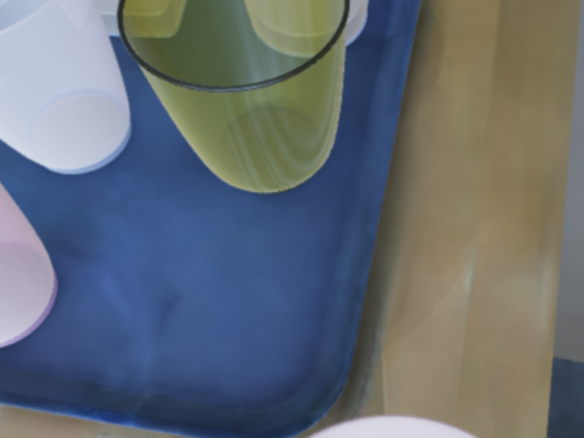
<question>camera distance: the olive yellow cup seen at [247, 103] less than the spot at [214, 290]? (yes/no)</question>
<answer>yes</answer>
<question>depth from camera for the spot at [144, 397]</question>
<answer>19.0cm or so.</answer>
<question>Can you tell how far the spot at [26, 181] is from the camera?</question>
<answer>Maybe 25.4cm.</answer>
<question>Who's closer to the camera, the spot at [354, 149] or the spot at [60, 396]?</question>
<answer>the spot at [60, 396]</answer>
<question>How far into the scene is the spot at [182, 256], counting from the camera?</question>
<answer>It's 22.4cm away.</answer>
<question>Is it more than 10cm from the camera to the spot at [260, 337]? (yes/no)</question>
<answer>yes</answer>
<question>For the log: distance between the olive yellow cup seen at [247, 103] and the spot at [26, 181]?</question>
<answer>My estimate is 12.9cm.</answer>
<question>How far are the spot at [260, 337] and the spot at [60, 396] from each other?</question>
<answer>roughly 7.1cm</answer>
